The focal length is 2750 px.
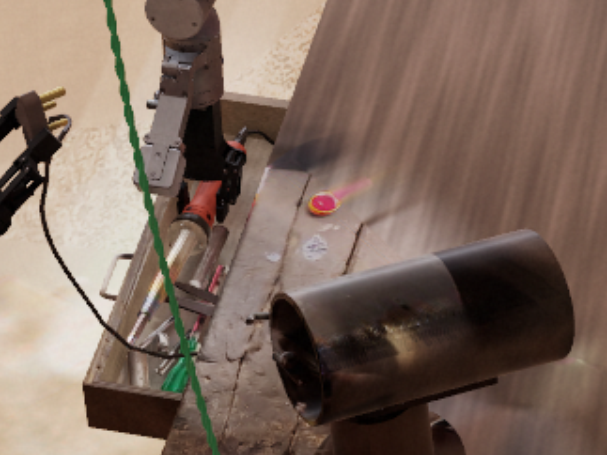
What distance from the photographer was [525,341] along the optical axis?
7.401ft

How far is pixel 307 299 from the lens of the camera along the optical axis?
221.7cm

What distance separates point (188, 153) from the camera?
2.705 m

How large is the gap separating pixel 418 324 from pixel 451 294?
1.58 inches

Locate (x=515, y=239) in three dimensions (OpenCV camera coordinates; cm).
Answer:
(17.7, 1.0, 228.5)

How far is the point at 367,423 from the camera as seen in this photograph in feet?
7.469

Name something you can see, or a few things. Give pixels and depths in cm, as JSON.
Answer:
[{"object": "cylindrical machine housing", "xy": [438, 335], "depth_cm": 222.4}]

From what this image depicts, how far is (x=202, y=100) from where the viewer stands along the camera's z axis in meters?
2.646

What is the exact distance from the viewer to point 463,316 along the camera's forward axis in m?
2.232

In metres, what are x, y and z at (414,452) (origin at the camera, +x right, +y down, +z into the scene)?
(0.093, 0.189, 2.308)

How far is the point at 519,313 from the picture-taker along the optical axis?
2247 mm

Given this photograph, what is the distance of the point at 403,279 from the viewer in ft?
7.347
